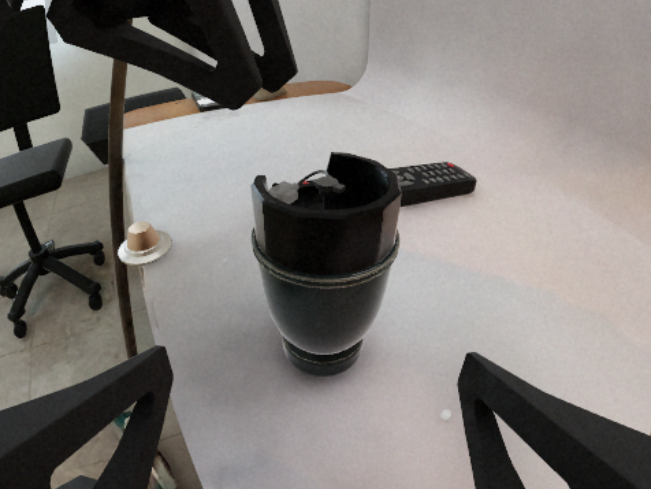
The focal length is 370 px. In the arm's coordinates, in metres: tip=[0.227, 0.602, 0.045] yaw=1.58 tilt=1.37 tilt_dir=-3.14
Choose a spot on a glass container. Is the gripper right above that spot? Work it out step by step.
Glass container: at (312, 271)
Spot straight below the gripper: (314, 454)
Offset right in the picture ≈ -0.003 m
Offset up in the picture ≈ 0.036 m
Picture right, in the arm's axes = (cos(yaw), sin(yaw)) = (cos(1.58), sin(1.58)) = (-0.009, 1.000)
Picture up, in the arm's axes = (-sin(yaw), cos(yaw)) = (-1.000, -0.009)
Move = offset right × picture right + offset up × picture up = -0.003 × (-0.009, 1.000) + 0.036 × (-1.000, -0.009) = (-0.036, -0.003) m
Target = tip + move = (0.227, 0.602) + (-0.036, -0.003) = (0.191, 0.599) m
Distance to move = √((-0.036)² + (-0.003)²) = 0.036 m
Lined up (within 0.02 m)? 0.036 ≥ 0.02, so no
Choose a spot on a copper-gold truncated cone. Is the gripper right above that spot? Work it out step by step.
Copper-gold truncated cone: at (147, 241)
Spot straight below the gripper: (314, 454)
Offset right in the picture ≈ -0.130 m
Offset up in the picture ≈ 0.142 m
Picture right, in the arm's axes = (cos(yaw), sin(yaw)) = (cos(1.58), sin(1.58)) = (-0.009, 1.000)
Picture up, in the arm's axes = (-sin(yaw), cos(yaw)) = (-1.000, -0.009)
Move = offset right × picture right + offset up × picture up = -0.130 × (-0.009, 1.000) + 0.142 × (-1.000, -0.009) = (-0.141, -0.131) m
Target = tip + move = (0.227, 0.602) + (-0.141, -0.131) = (0.086, 0.471) m
Distance to move = √((-0.141)² + (-0.131)²) = 0.192 m
Lined up (within 0.02 m)? 0.192 ≥ 0.02, so no
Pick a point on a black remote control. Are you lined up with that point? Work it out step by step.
Black remote control: at (417, 184)
Spot straight below the gripper: (314, 454)
Offset right in the picture ≈ 0.088 m
Offset up in the picture ≈ 0.232 m
Picture right, in the arm's axes = (cos(yaw), sin(yaw)) = (cos(1.58), sin(1.58)) = (-0.009, 1.000)
Picture up, in the arm's axes = (-sin(yaw), cos(yaw)) = (-1.000, -0.009)
Move = offset right × picture right + offset up × picture up = 0.088 × (-0.009, 1.000) + 0.232 × (-1.000, -0.009) = (-0.233, 0.086) m
Target = tip + move = (0.227, 0.602) + (-0.233, 0.086) = (-0.006, 0.688) m
Distance to move = √((-0.233)² + 0.086²) = 0.248 m
Lined up (within 0.02 m)? 0.248 ≥ 0.02, so no
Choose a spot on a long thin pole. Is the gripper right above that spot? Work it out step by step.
Long thin pole: at (116, 149)
Spot straight below the gripper: (314, 454)
Offset right in the picture ≈ -0.264 m
Offset up in the picture ≈ 0.338 m
Picture right, in the arm's axes = (cos(yaw), sin(yaw)) = (cos(1.58), sin(1.58)) = (-0.009, 1.000)
Picture up, in the arm's axes = (-sin(yaw), cos(yaw)) = (-1.000, -0.009)
Move = offset right × picture right + offset up × picture up = -0.264 × (-0.009, 1.000) + 0.338 × (-1.000, -0.009) = (-0.336, -0.267) m
Target = tip + move = (0.227, 0.602) + (-0.336, -0.267) = (-0.109, 0.335) m
Distance to move = √((-0.336)² + (-0.267)²) = 0.429 m
Lined up (within 0.02 m)? 0.429 ≥ 0.02, so no
